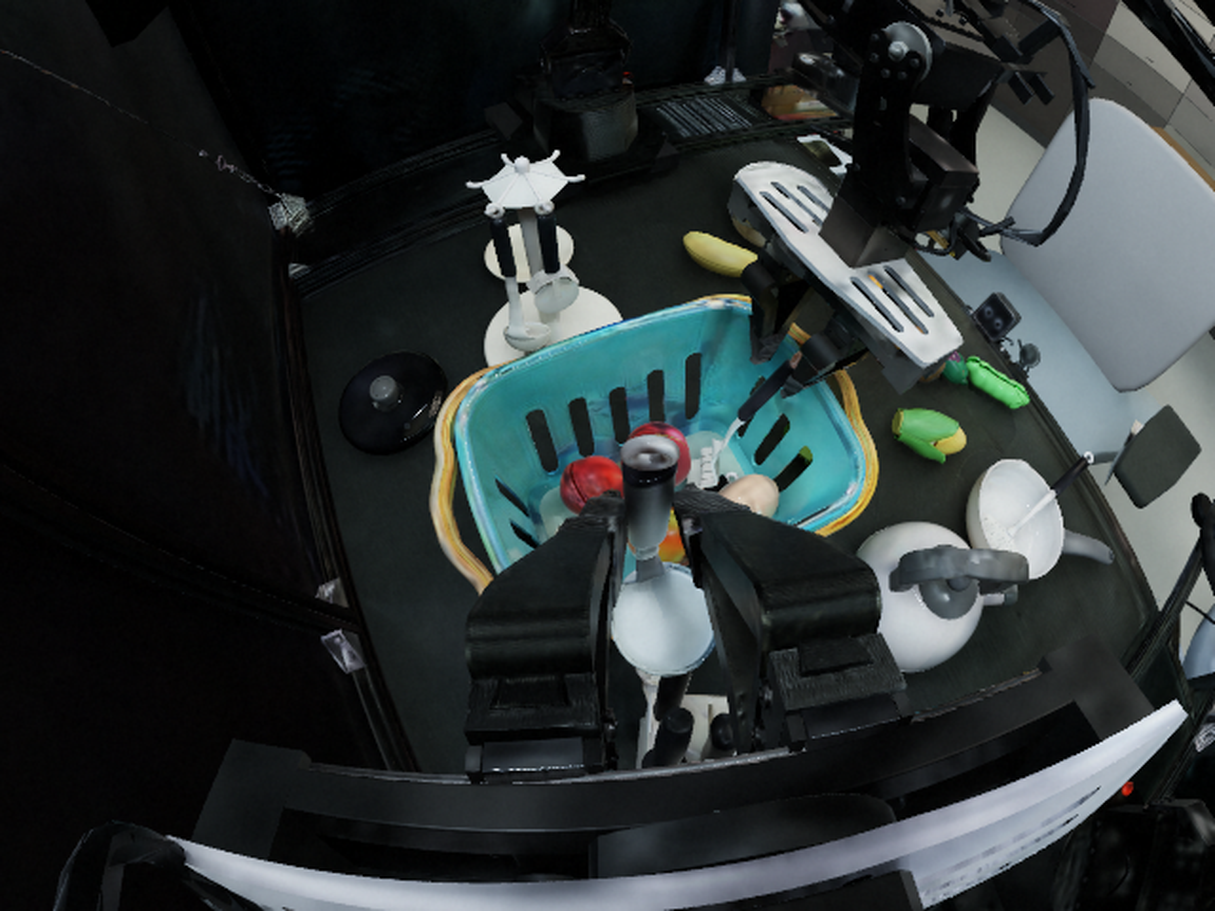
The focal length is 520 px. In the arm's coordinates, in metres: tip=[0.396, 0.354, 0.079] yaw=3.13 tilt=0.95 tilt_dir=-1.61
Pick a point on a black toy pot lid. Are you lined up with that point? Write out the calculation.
Black toy pot lid: at (382, 388)
Going straight down, the gripper lands at: (633, 594)
Offset right in the image ≈ -0.208 m
Offset up in the image ≈ 0.210 m
Image right, in the arm's axes = (cos(yaw), sin(yaw)) = (cos(3.13), sin(3.13)) = (-1.000, 0.012)
Image up, in the arm's axes = (-sin(yaw), cos(yaw)) = (-0.012, -1.000)
Move = offset right * image right + offset up * image up = -0.208 * (-1.000, 0.012) + 0.210 * (-0.012, -1.000) = (0.205, -0.212) m
Target = tip + move = (0.396, 0.354) + (0.205, -0.212) = (0.601, 0.142) m
Distance to move = sqrt(0.205^2 + (-0.212)^2) = 0.295 m
Lined up (within 0.02 m)? 0.295 >= 0.02, so no
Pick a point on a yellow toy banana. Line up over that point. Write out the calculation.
Yellow toy banana: at (699, 247)
Going straight down, the gripper lands at: (633, 594)
Offset right in the image ≈ 0.110 m
Offset up in the image ≈ 0.360 m
Image right, in the arm's axes = (cos(yaw), sin(yaw)) = (cos(3.13), sin(3.13)) = (-1.000, 0.012)
Image up, in the arm's axes = (-sin(yaw), cos(yaw)) = (-0.012, -1.000)
Move = offset right * image right + offset up * image up = 0.110 * (-1.000, 0.012) + 0.360 * (-0.012, -1.000) = (-0.114, -0.359) m
Target = tip + move = (0.396, 0.354) + (-0.114, -0.359) = (0.282, -0.005) m
Distance to move = sqrt((-0.114)^2 + (-0.359)^2) = 0.377 m
Lined up already (within 0.02 m)? 0.377 >= 0.02, so no
